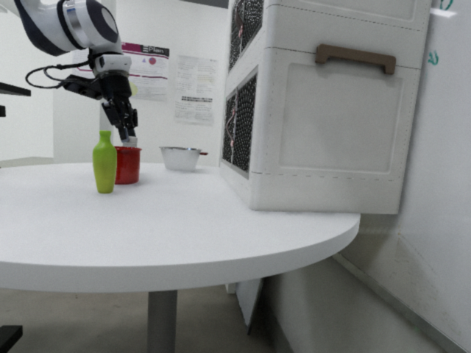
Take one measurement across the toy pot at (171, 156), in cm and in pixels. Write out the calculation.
Actual size ≈ 8.4 cm
Edge pixels: (182, 171), (183, 147)
Size in pixels = √((183 − 182)² + (171 − 147)²) = 24 px
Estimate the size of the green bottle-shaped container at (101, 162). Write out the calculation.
Actual size ≈ 12.0 cm
Edge pixels: (104, 130), (104, 193)
Size in pixels = 193 − 130 = 63 px
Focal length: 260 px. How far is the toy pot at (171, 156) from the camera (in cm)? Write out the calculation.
Depth = focal length × actual size ÷ size in pixels = 260 × 8.4 ÷ 24 = 91.0 cm
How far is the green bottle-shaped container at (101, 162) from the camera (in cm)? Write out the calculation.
Depth = focal length × actual size ÷ size in pixels = 260 × 12.0 ÷ 63 = 49.5 cm
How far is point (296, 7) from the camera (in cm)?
41.8
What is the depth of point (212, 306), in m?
1.361
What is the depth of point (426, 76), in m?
0.474
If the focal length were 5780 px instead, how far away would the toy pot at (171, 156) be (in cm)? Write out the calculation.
Depth = focal length × actual size ÷ size in pixels = 5780 × 8.4 ÷ 24 = 2023.0 cm
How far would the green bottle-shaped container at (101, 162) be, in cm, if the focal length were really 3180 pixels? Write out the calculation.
Depth = focal length × actual size ÷ size in pixels = 3180 × 12.0 ÷ 63 = 605.7 cm
